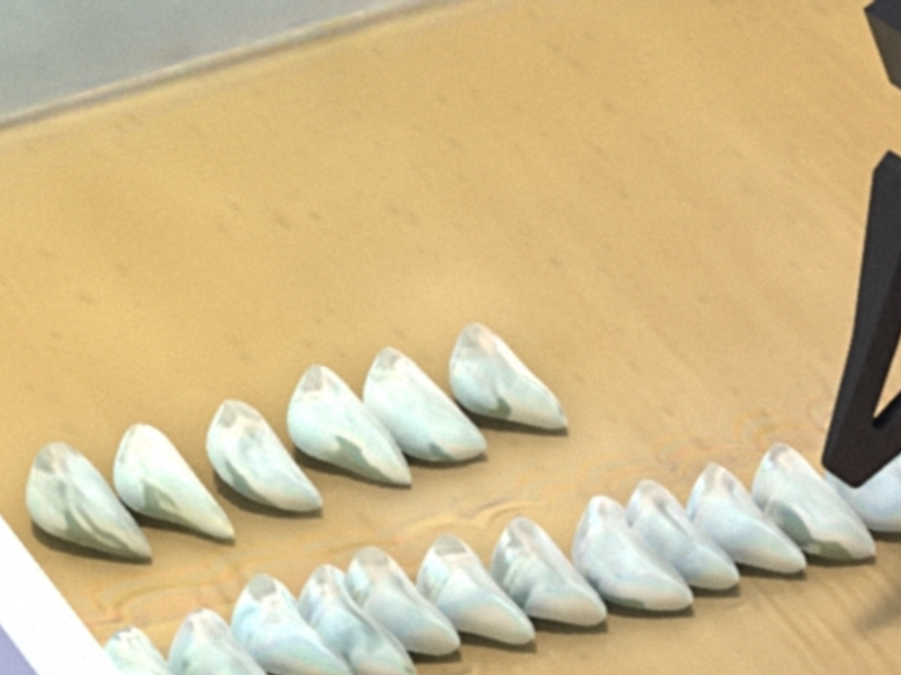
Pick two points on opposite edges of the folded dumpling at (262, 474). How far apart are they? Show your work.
Real size ≈ 3.1 cm
Edge pixels: (217, 413), (288, 509)
Size in the image = √((288 - 217)² + (509 - 413)²) = 119 px
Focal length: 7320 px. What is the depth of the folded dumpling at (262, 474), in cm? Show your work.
Distance = focal length × real size / size in the image = 7320 × 3.1 / 119 = 190.7 cm
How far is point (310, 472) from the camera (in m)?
1.919
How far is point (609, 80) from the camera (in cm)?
206.4
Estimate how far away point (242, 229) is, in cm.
201.3
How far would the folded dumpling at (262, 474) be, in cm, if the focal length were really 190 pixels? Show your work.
Distance = focal length × real size / size in the image = 190 × 3.1 / 119 = 4.9 cm
